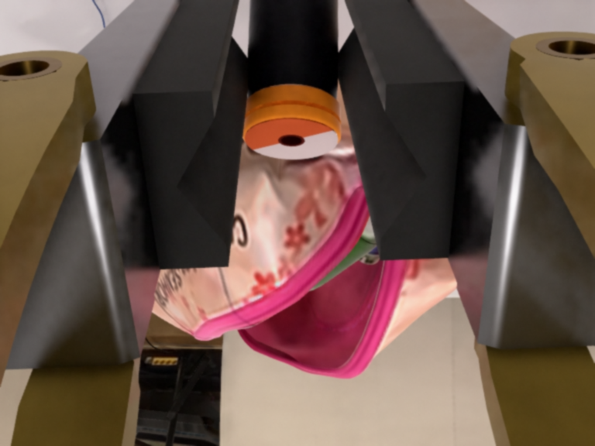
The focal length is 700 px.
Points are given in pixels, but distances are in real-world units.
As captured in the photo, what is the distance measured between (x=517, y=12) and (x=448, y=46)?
0.502 feet

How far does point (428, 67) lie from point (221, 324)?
18.7 centimetres

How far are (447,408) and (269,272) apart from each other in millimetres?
288

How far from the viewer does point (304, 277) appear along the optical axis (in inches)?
8.79

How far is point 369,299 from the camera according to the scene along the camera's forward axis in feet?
0.986

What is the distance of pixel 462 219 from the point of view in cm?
7.0

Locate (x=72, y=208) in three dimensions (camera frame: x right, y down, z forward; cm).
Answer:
(-1.8, -0.1, 5.6)

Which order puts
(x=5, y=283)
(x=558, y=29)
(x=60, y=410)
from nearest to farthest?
(x=5, y=283)
(x=60, y=410)
(x=558, y=29)

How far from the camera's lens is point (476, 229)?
0.065 metres

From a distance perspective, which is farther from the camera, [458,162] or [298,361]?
[298,361]

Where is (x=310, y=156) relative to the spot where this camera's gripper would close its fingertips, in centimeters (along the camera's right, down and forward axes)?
(0.4, 2.4, 0.3)

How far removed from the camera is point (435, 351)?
0.482 m

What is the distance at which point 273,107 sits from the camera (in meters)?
0.118

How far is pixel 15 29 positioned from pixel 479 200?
0.264 metres

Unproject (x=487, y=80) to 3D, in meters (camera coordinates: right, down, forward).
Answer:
(0.017, -0.013, 0.064)

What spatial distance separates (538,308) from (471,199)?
0.012 meters

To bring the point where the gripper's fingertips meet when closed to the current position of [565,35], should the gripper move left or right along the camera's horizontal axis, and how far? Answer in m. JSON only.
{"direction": "right", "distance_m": 0.024}

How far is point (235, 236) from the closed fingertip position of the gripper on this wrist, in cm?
11.3

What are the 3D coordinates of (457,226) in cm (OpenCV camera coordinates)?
(1.6, 0.0, 7.2)

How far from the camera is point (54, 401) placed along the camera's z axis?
2.42 inches

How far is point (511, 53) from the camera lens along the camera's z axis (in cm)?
5.6

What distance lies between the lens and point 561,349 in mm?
66

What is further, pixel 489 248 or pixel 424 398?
pixel 424 398

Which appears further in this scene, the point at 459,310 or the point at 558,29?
the point at 459,310

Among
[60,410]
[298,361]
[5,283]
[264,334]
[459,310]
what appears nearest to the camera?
[5,283]

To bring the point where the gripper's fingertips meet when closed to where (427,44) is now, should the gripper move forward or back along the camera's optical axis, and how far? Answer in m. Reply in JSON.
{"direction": "back", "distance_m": 0.050}
